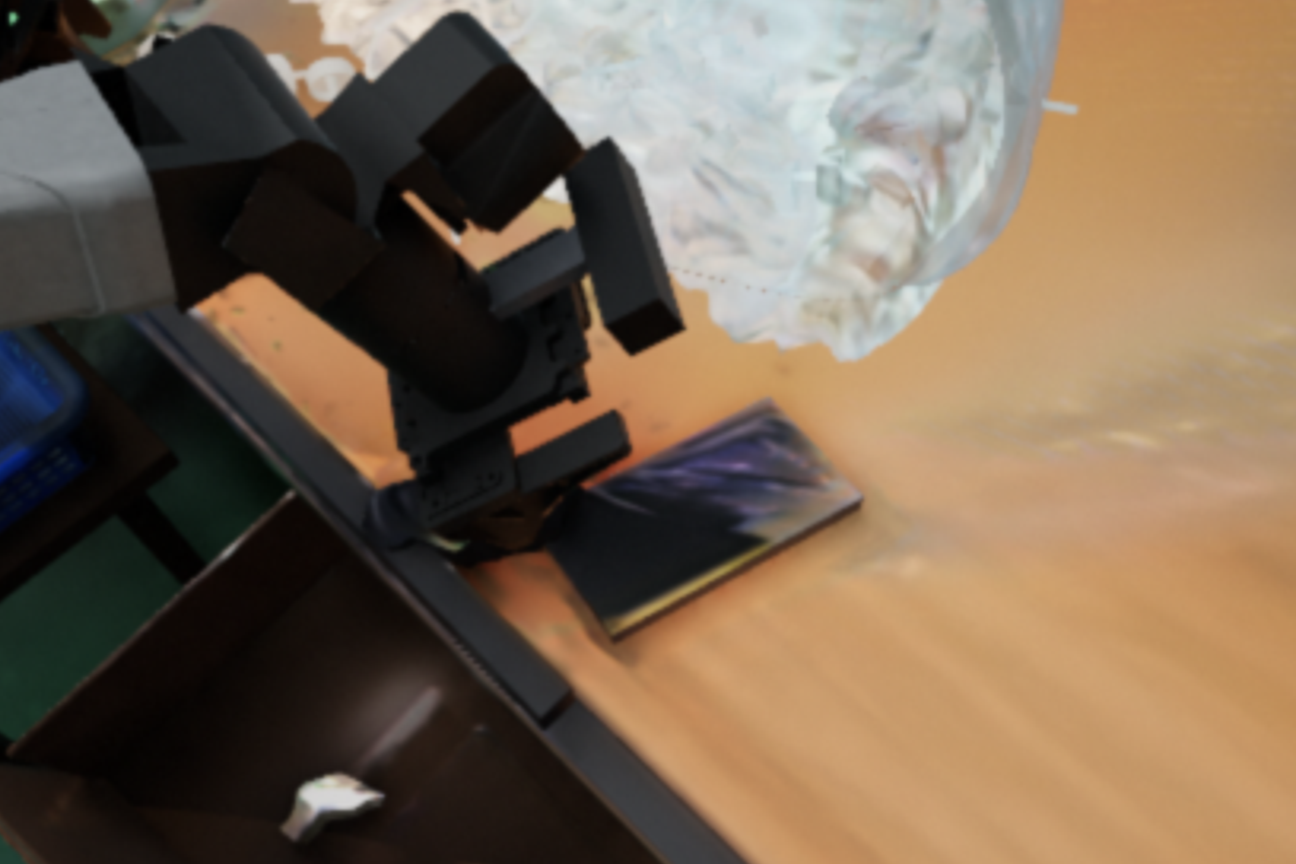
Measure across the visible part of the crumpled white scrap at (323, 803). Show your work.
Real size ≈ 6.1 cm
Endpoints: (279, 826), (363, 784)
Size in the image = √((363 - 279)² + (826 - 784)²) = 94 px
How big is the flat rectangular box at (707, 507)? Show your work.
Real size ≈ 15.9 cm
Endpoints: (569, 584), (816, 447)
Size in the image = √((816 - 569)² + (584 - 447)²) = 282 px
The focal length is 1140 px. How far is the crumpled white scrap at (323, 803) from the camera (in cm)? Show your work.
Depth = focal length × real size / size in the image = 1140 × 6.1 / 94 = 74.0 cm
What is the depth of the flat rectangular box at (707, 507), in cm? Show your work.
Depth = focal length × real size / size in the image = 1140 × 15.9 / 282 = 64.3 cm
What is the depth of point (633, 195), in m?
0.470
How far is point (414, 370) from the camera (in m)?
0.468
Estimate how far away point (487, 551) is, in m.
0.607
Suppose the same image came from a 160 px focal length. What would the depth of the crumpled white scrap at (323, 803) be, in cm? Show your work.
Depth = focal length × real size / size in the image = 160 × 6.1 / 94 = 10.4 cm
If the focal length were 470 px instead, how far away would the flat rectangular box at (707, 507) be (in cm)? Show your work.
Depth = focal length × real size / size in the image = 470 × 15.9 / 282 = 26.5 cm
